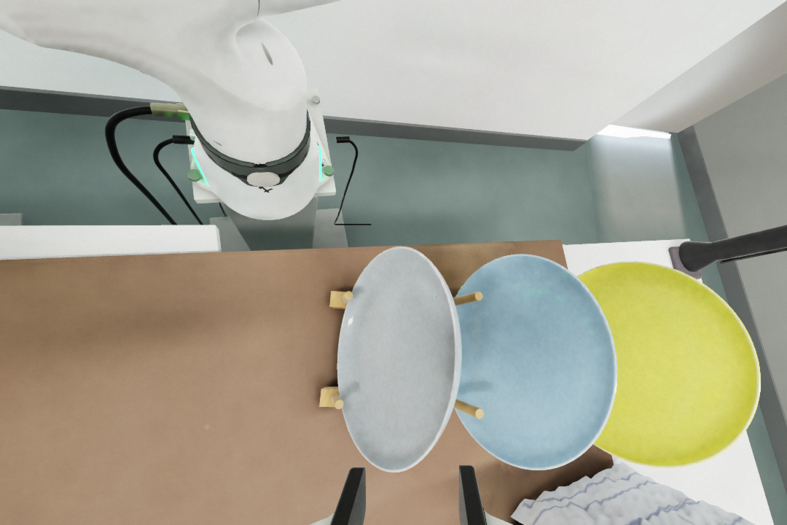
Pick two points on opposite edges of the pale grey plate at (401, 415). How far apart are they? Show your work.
True span ≈ 18.4 cm
Edges: (399, 246), (399, 471)
Apparent span = 471 − 246 = 225 px
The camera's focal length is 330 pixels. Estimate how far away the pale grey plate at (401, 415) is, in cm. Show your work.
Distance = focal length × true span ÷ apparent span = 330 × 18.4 ÷ 225 = 27.0 cm
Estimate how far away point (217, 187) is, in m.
0.430
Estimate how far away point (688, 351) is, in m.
0.289
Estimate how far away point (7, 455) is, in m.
0.264
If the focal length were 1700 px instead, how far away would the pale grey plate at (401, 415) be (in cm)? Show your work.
Distance = focal length × true span ÷ apparent span = 1700 × 18.4 ÷ 225 = 139.0 cm
